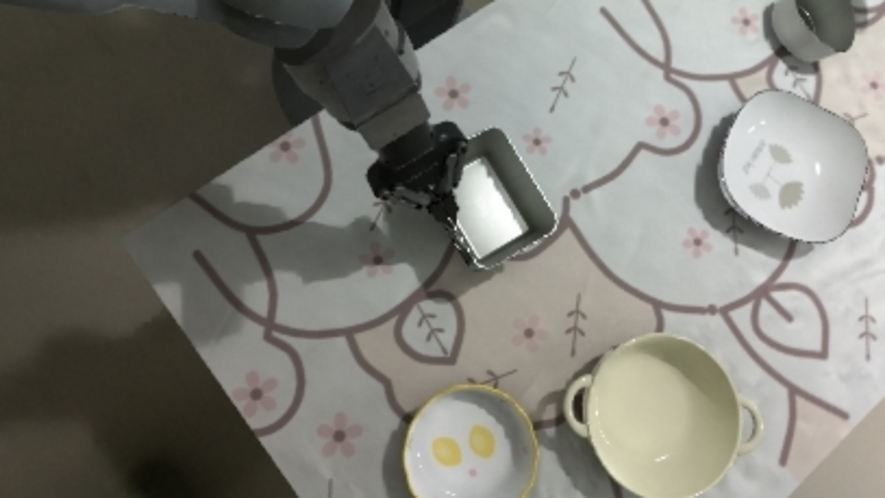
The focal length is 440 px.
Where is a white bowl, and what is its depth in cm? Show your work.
Pixel: (464, 457)
Edges: (402, 456), (537, 456)
Apparent span = 537 - 402 = 135 px
Real span: about 14.4 cm
Depth = focal length * real span / apparent span = 440 * 14.4 / 135 = 46.9 cm
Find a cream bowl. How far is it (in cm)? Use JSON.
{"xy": [657, 405], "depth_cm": 52.5}
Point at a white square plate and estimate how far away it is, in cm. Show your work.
Pixel: (781, 183)
Edges: (726, 134), (858, 200)
Apparent span = sqrt((858 - 726)^2 + (200 - 134)^2) = 148 px
Real span: about 18.2 cm
Depth = focal length * real span / apparent span = 440 * 18.2 / 148 = 54.1 cm
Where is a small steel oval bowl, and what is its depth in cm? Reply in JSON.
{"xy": [809, 18], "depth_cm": 62.6}
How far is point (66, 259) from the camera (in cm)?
120.6
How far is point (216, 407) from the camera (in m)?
1.19
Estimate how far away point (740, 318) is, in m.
0.56
